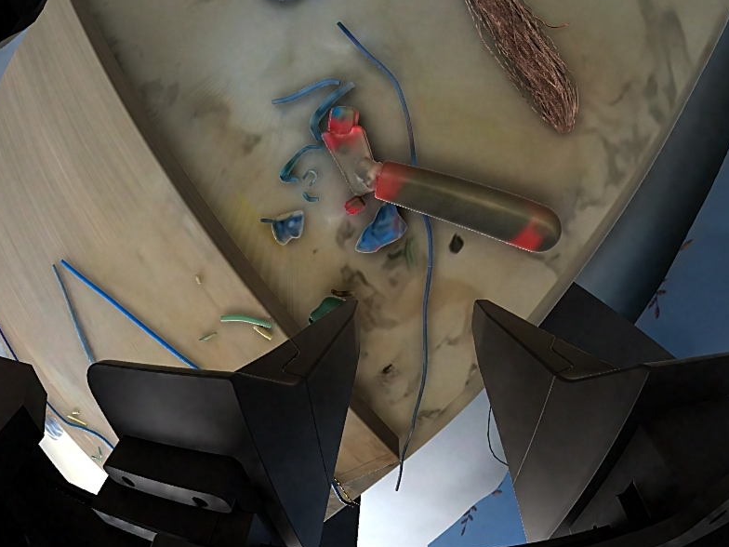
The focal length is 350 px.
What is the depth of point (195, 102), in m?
0.205
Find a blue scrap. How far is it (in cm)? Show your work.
Location: (371, 239)
Edge pixels: (369, 252), (397, 212)
Size in pixels = √((397 - 369)² + (252 - 212)²) = 49 px
Real size ≈ 3.4 cm
Depth = focal length × real size / size in pixels = 350 × 3.4 / 49 = 24.3 cm
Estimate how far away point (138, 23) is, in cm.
17.3
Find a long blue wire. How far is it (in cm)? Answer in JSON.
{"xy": [422, 385], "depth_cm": 28.2}
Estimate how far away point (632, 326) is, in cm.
34.4
